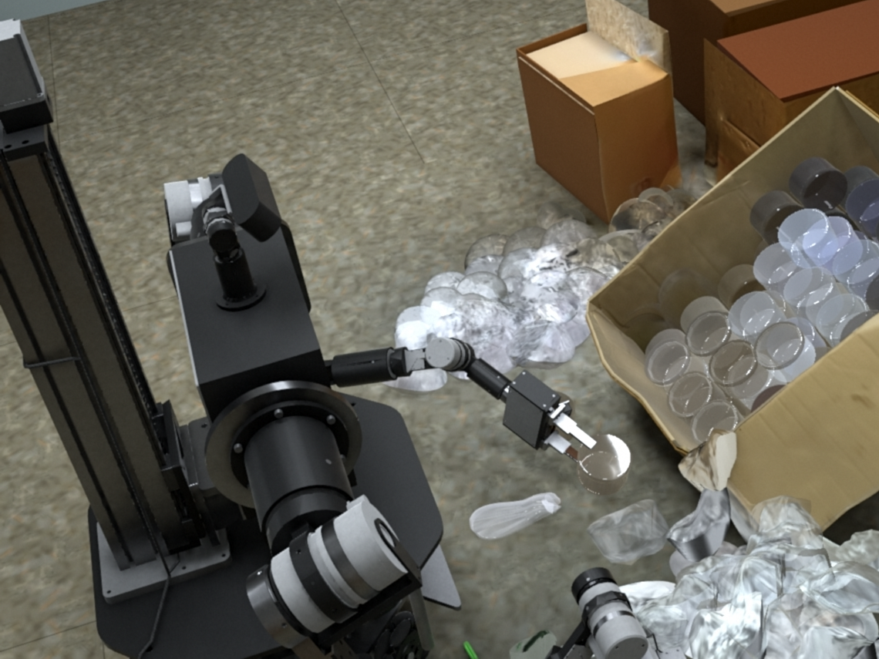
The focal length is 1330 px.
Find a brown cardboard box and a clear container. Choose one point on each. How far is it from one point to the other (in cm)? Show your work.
Brown cardboard box: pixel (613, 113), depth ≈ 294.8 cm
Clear container: pixel (611, 456), depth ≈ 230.7 cm
Gap across the image ≈ 68.3 cm
Depth gap = 294.8 - 230.7 = 64.1 cm
Straight-line distance = √(gap across the image² + depth gap²) = √(68.3² + 64.1²) = 93.7 cm
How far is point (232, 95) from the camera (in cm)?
388.3
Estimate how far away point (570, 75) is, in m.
3.077
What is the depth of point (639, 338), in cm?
258.2
